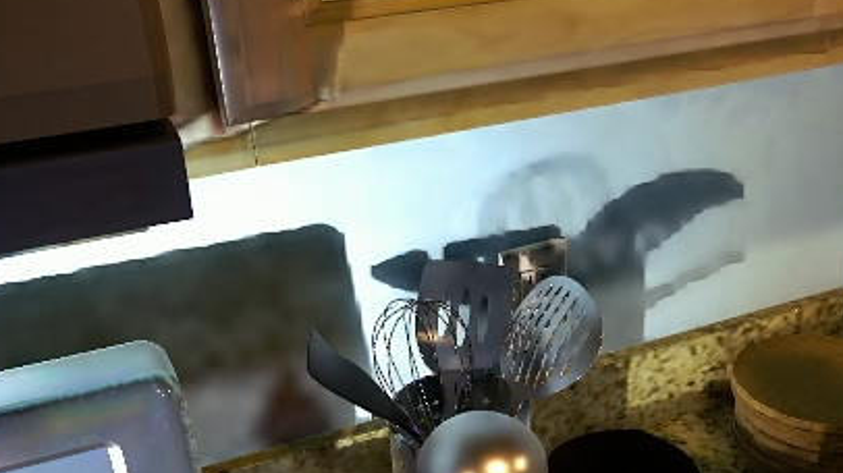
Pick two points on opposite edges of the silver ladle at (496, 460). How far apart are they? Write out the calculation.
Actual size: about 8.9 cm
Edge pixels: (417, 460), (545, 460)
Size in pixels = 545 - 417 = 128 px
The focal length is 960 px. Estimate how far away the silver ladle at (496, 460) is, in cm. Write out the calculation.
Distance = focal length * actual size / size in pixels = 960 * 8.9 / 128 = 66.8 cm
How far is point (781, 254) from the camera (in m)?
1.059
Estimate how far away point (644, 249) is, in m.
0.974
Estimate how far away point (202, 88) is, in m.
0.419
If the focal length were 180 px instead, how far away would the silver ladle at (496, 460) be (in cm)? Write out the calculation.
Distance = focal length * actual size / size in pixels = 180 * 8.9 / 128 = 12.5 cm
